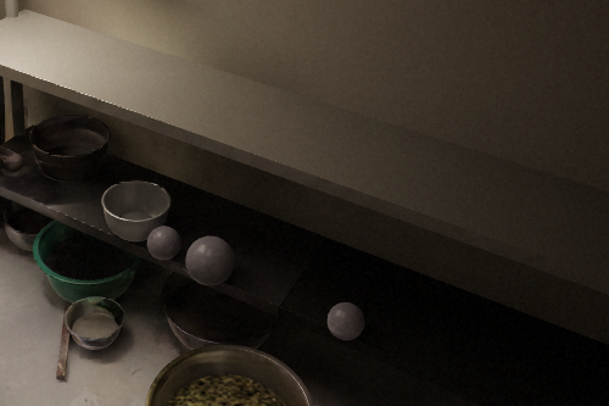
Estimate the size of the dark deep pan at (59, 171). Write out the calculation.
Real size ~ 24.5 cm
Opposite edges: (33, 148), (108, 148)
Size in pixels = 108 - 33 = 75 px
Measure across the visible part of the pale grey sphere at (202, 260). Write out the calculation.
Real size ~ 14.0 cm
Opposite edges: (185, 260), (235, 260)
Size in pixels = 235 - 185 = 50 px
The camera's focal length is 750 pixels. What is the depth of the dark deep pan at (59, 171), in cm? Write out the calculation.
Depth = focal length * real size / size in pixels = 750 * 24.5 / 75 = 245.0 cm
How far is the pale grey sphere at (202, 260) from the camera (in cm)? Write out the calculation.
Depth = focal length * real size / size in pixels = 750 * 14.0 / 50 = 210.0 cm
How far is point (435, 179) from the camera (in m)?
1.867
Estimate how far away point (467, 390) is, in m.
1.909
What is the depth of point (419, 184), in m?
1.843
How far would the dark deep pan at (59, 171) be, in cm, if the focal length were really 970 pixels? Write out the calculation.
Depth = focal length * real size / size in pixels = 970 * 24.5 / 75 = 316.9 cm
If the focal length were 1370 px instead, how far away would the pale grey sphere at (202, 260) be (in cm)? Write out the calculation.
Depth = focal length * real size / size in pixels = 1370 * 14.0 / 50 = 383.6 cm
